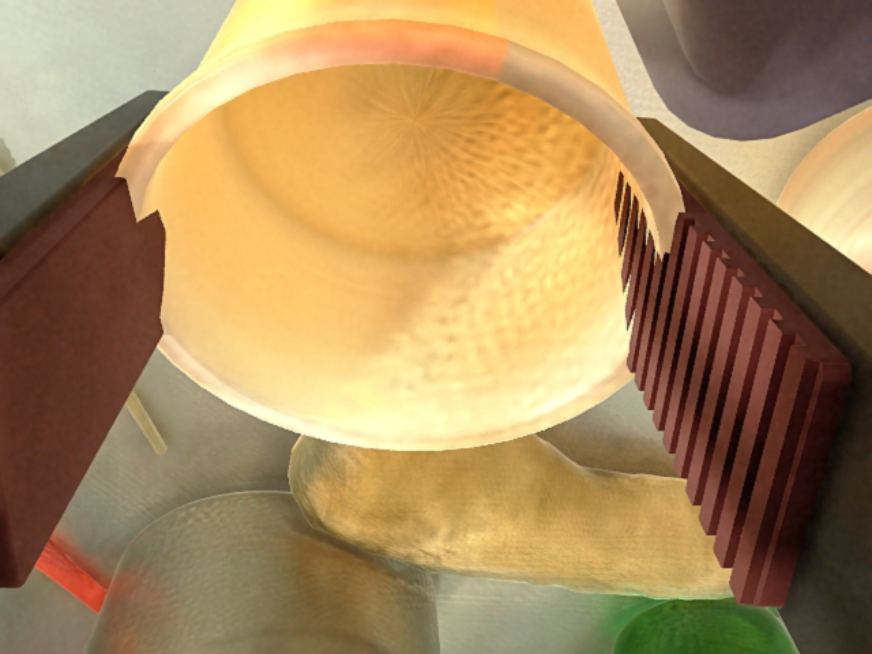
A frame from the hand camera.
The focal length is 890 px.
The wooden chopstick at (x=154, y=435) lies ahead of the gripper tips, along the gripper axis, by 211 mm.
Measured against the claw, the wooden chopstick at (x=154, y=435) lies left.
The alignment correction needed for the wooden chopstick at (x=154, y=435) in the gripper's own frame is 112 mm to the left and 175 mm down.
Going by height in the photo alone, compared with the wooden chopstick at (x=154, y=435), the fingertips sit higher.
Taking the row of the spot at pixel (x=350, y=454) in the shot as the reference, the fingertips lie above it.
